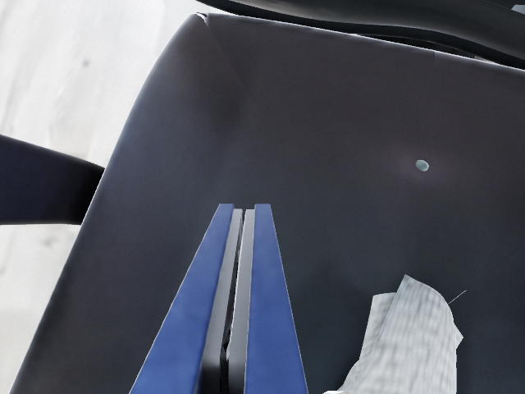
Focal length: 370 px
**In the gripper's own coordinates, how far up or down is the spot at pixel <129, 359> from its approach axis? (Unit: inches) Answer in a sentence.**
The gripper's vertical error to the spot at pixel <129, 359>, expressed in its own frame, is 5.4 inches down.

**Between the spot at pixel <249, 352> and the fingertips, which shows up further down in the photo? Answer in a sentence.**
In the photo, the spot at pixel <249, 352> appears further down.

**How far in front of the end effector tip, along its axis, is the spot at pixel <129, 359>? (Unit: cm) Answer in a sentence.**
The forward offset of the spot at pixel <129, 359> from the gripper's fingertips along the approach axis is 11.6 centimetres.

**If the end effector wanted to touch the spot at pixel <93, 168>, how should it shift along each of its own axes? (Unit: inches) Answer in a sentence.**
Measured from the fingertips in the end effector's frame, the spot at pixel <93, 168> lies 5.8 inches to the left, 1.5 inches down and 9.4 inches forward.

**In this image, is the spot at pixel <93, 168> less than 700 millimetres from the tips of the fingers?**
Yep

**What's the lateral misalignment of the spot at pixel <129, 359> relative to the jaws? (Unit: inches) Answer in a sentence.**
Relative to the jaws, the side-to-side position of the spot at pixel <129, 359> is 3.3 inches to the left.

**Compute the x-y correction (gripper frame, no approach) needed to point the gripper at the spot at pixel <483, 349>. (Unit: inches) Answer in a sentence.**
The in-plane displacement from the gripper axis to the spot at pixel <483, 349> amounts to 6.4 inches to the right and 5.6 inches down.

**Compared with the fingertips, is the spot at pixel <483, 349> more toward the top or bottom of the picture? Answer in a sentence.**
The spot at pixel <483, 349> is nearer the bottom of the picture than the fingertips.

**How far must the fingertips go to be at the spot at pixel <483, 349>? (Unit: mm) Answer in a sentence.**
The distance from the fingertips to the spot at pixel <483, 349> is 252 millimetres.

